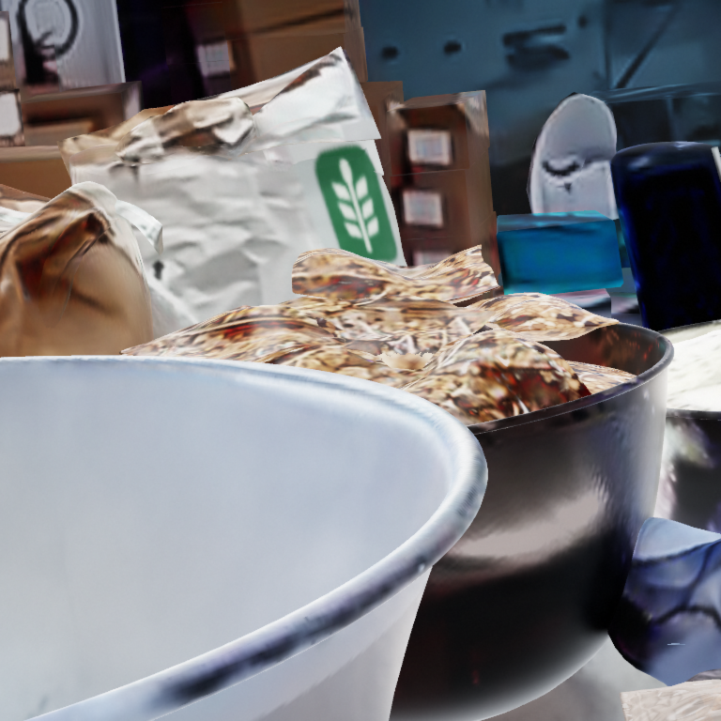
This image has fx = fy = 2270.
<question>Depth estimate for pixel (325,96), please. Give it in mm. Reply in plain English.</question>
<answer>About 2030 millimeters from the camera.</answer>
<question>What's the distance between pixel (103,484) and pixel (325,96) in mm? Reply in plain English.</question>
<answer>~1014 millimeters</answer>
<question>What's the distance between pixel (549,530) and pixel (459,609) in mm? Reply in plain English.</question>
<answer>My estimate is 60 millimeters.</answer>
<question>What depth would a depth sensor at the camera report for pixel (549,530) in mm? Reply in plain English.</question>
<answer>Maybe 1126 millimeters.</answer>
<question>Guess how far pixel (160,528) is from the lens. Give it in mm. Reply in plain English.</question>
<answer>1040 millimeters from the camera.</answer>
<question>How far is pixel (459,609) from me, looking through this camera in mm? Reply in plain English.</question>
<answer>Close to 1118 millimeters.</answer>
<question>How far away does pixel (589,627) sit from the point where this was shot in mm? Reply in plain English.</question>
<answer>1173 millimeters, roughly.</answer>
